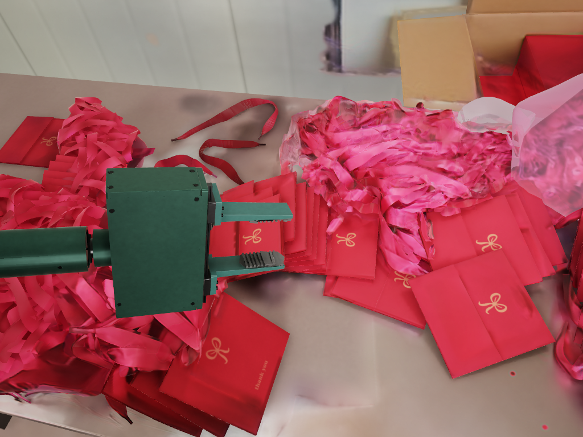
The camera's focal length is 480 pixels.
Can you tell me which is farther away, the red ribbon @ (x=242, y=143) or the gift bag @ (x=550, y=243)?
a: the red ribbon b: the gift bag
a: the red ribbon
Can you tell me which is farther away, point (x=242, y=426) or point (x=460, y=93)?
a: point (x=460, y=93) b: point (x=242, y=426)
a: point (x=460, y=93)
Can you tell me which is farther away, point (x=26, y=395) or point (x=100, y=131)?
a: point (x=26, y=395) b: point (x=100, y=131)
b: point (x=100, y=131)
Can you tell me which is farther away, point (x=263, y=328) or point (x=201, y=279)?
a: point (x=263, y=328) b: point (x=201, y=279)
a: point (x=263, y=328)
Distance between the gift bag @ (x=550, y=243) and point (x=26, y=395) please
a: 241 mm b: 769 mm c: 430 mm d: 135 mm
b: 769 mm
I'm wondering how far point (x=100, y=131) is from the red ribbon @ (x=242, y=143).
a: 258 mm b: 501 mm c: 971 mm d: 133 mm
a: 258 mm
